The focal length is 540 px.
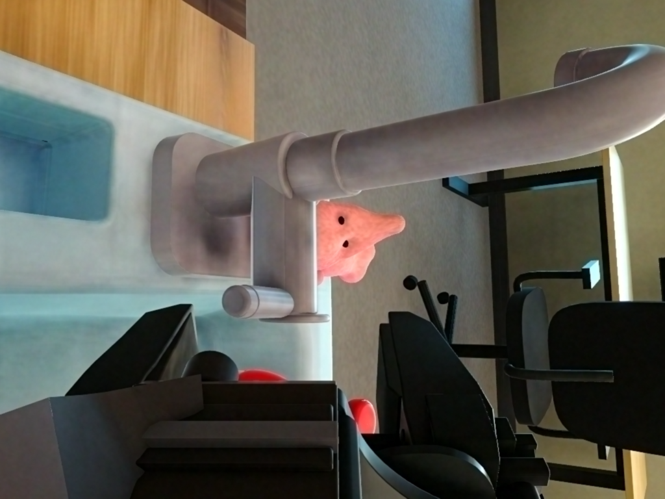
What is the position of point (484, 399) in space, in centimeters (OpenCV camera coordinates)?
(2.9, 2.8, 10.3)

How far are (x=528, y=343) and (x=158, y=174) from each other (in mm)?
1918

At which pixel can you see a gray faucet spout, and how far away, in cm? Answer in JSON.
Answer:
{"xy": [578, 113], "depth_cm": 13.4}

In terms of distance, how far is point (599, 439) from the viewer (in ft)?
5.662

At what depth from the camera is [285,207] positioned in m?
0.179

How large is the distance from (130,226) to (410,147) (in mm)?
98

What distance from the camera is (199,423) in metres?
0.053

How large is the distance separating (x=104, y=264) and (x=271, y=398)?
0.134 meters

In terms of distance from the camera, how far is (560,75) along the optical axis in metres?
0.192

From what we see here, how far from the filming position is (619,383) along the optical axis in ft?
5.484

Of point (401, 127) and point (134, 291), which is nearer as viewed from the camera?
point (401, 127)

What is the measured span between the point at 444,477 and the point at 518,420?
201.2cm

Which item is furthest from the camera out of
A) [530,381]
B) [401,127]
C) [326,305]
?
[530,381]

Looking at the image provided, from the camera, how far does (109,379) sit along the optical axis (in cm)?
10.6

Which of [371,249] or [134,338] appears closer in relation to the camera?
[134,338]

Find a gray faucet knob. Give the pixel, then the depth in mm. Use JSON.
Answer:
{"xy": [259, 299], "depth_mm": 151}

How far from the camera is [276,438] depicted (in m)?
0.051

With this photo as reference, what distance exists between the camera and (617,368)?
1670 mm

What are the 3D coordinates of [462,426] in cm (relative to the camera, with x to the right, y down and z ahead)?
(2.3, 3.1, 9.5)
